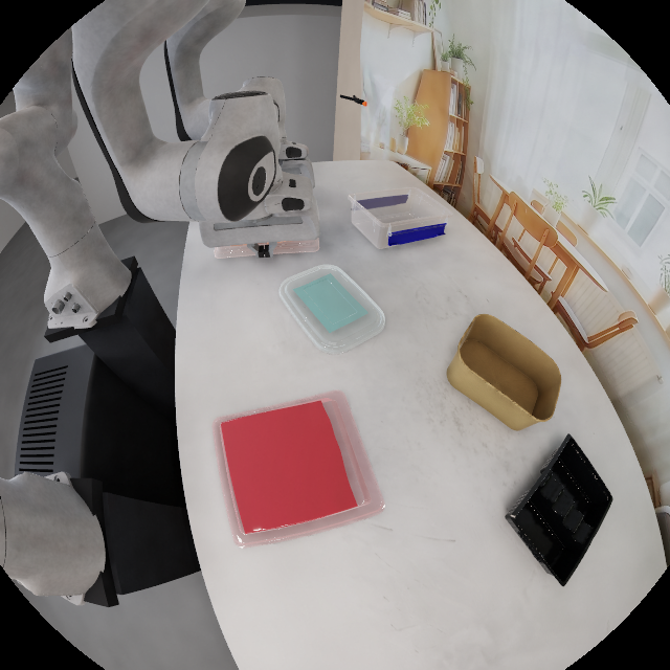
Which one is deeper in the image, the clear teal container lid at x=335, y=330 or the red rectangular slab at x=274, y=471?
The clear teal container lid.
Compared with the clear storage box at x=404, y=224, is the black plastic container at x=542, y=512 closer to the camera?
Yes.
Which of pixel x=198, y=384 and pixel x=242, y=310 is the camera farther from?
Pixel x=242, y=310.
Is it pixel x=144, y=467 or pixel x=385, y=348 that's farther from the camera?
Pixel x=144, y=467.
